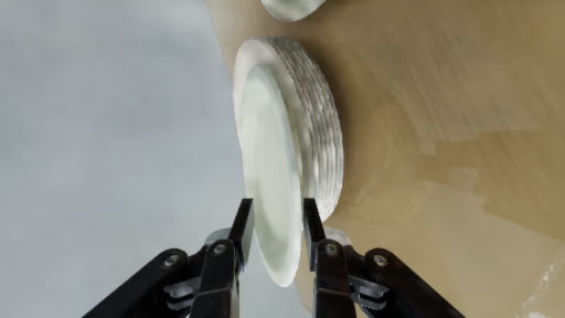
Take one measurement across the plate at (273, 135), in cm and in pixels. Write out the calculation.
Real size: about 18.5 cm
Edges: (257, 62), (285, 287)
Apparent size = sqrt((285 - 257)^2 + (287 - 62)^2) = 227 px
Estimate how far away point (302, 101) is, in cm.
13.7
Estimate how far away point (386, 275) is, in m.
0.07
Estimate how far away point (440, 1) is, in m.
0.09
